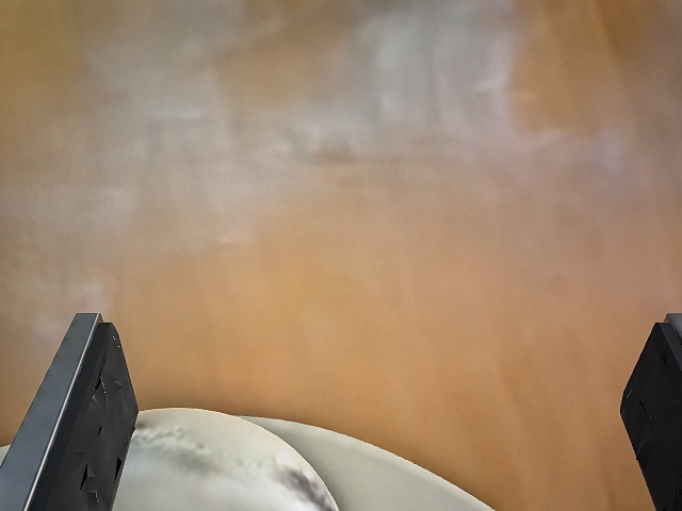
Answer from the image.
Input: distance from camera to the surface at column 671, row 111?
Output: About 21.0 centimetres
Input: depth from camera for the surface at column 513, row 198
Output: About 20.8 centimetres
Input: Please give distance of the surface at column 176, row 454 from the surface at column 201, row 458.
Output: About 0.6 centimetres
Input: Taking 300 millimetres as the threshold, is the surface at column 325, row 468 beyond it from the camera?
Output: No
